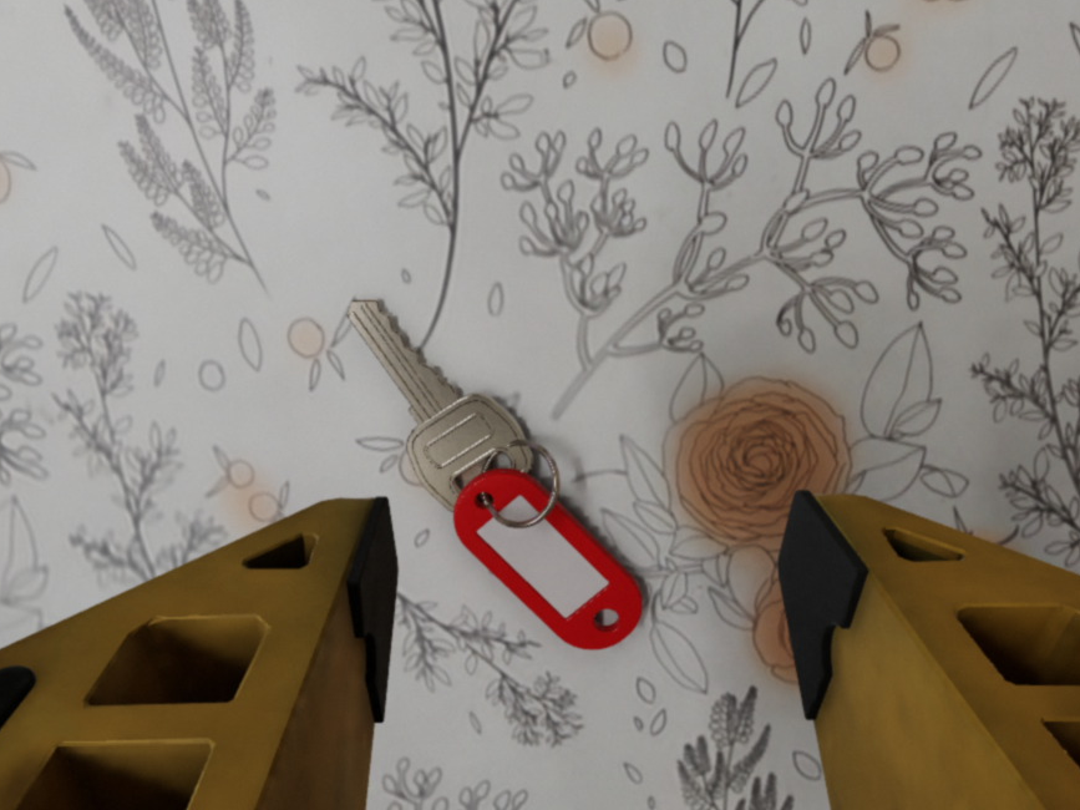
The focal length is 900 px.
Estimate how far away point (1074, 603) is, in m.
0.072
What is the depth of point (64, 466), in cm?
20.0
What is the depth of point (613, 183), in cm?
18.7
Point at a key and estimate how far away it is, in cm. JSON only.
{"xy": [526, 511], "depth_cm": 19.5}
